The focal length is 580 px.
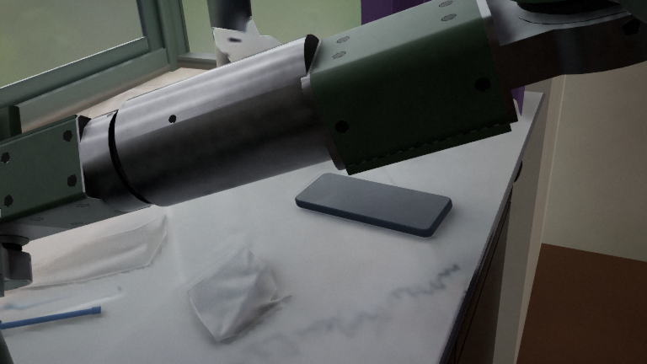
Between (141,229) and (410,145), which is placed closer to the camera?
(410,145)

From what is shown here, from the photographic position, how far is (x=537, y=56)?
0.810 ft

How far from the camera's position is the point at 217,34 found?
78.5cm

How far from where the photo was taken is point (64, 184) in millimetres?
320

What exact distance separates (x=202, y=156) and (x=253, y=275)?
0.880 feet

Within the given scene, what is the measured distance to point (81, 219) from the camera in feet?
1.187

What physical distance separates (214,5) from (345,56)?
64.1cm

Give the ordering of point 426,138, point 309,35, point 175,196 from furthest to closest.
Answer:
point 175,196, point 309,35, point 426,138

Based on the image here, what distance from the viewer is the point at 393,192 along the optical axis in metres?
0.683

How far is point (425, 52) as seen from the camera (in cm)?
25.3

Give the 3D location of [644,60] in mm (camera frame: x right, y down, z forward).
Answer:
(130, -49, 233)

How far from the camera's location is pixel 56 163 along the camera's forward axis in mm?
324

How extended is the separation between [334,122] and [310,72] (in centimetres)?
2.6

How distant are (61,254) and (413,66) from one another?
1.564ft

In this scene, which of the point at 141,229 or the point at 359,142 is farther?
the point at 141,229

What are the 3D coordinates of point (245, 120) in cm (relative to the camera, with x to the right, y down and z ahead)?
(-3.8, -3.1, 28.4)

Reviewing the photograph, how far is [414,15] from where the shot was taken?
286 mm
